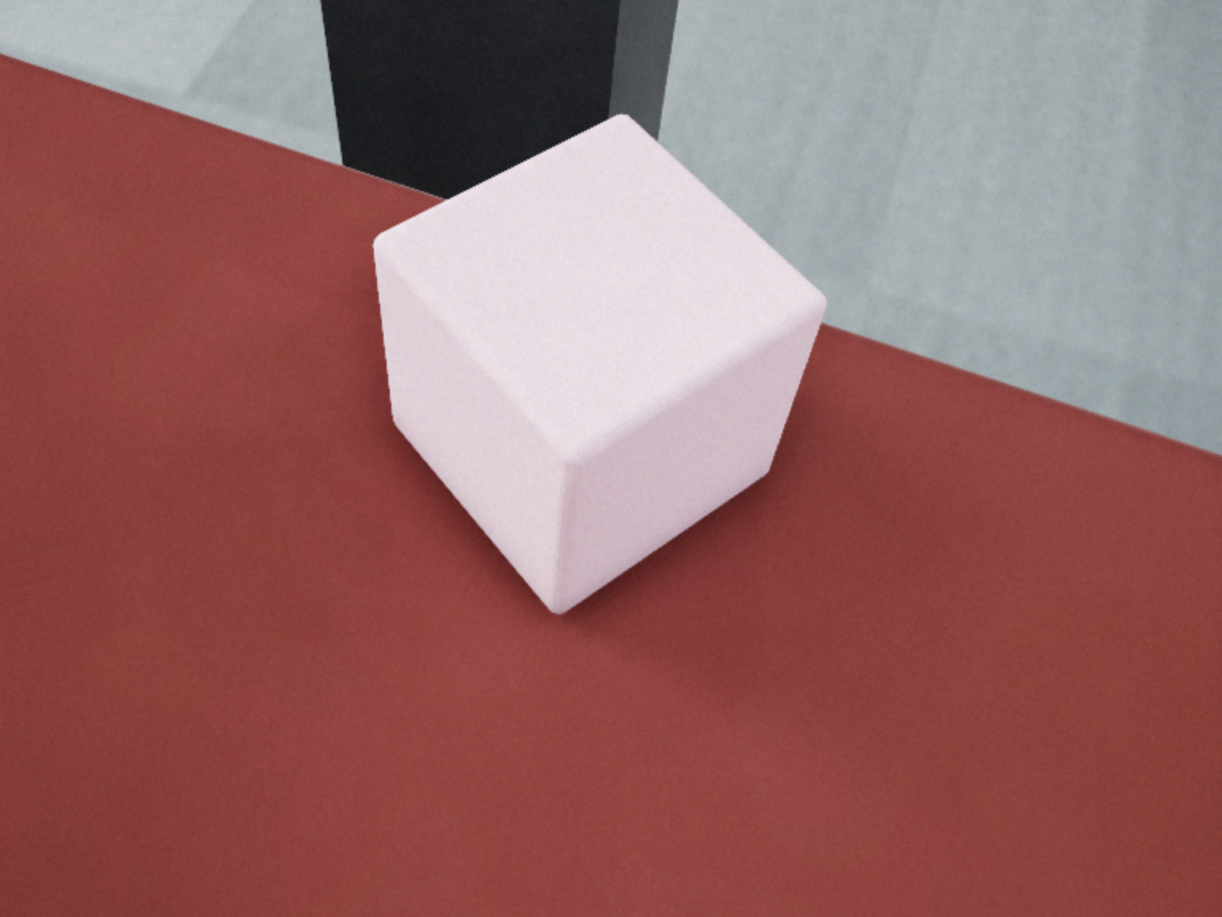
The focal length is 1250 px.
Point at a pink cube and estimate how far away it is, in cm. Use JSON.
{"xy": [624, 331], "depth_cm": 18.1}
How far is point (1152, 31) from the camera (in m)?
1.52
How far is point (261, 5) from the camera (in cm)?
141.8
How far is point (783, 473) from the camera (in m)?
0.23
